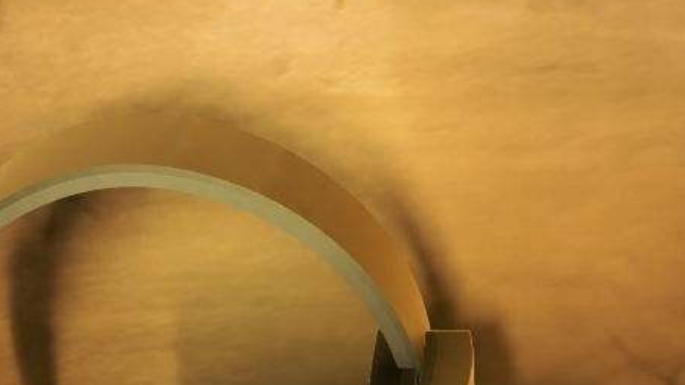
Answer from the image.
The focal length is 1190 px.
depth to the spot at pixel (430, 220) ... 20.4 cm
depth to the spot at pixel (29, 300) ... 22.2 cm
the spot at pixel (367, 155) camera range ... 20.3 cm
depth at the spot at pixel (115, 11) ... 20.5 cm
